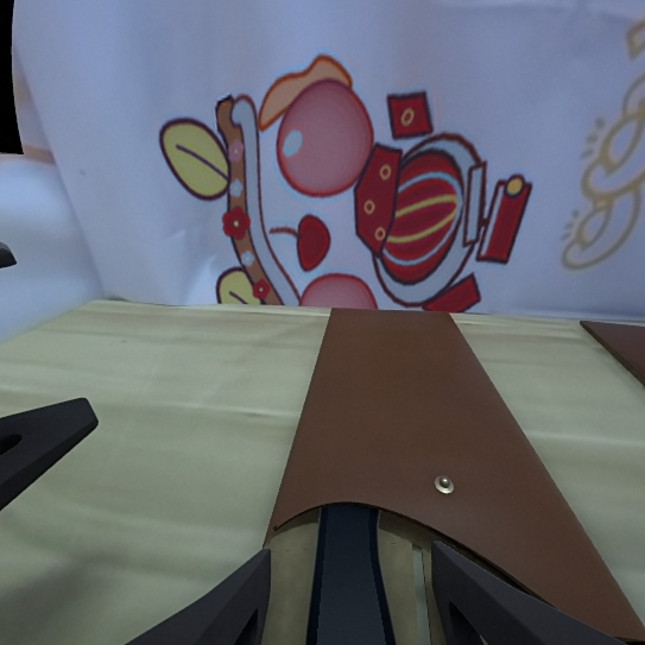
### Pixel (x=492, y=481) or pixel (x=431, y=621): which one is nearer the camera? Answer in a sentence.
Between pixel (x=431, y=621) and pixel (x=492, y=481), the nearer to the camera turns out to be pixel (x=431, y=621).

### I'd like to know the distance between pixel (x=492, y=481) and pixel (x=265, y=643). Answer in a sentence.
A string stretched from pixel (x=492, y=481) to pixel (x=265, y=643) would measure 9.5 cm.

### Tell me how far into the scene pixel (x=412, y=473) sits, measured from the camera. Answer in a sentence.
The camera depth at pixel (x=412, y=473) is 11.9 cm.

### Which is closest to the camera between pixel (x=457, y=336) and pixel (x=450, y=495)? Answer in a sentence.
Checking pixel (x=457, y=336) against pixel (x=450, y=495), the one with less depth is pixel (x=450, y=495).

